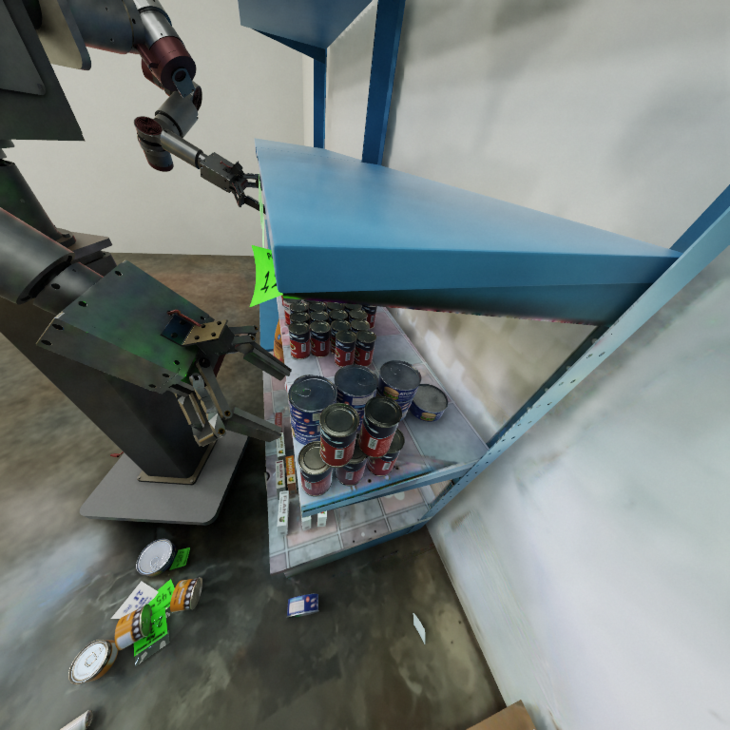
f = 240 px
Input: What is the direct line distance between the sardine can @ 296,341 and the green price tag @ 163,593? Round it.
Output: 0.83 m
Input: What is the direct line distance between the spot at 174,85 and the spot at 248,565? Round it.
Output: 1.33 m
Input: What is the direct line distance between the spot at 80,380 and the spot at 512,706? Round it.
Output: 1.20 m
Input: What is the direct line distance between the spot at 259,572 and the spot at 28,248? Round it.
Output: 0.96 m
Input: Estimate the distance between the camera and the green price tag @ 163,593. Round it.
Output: 0.71 m
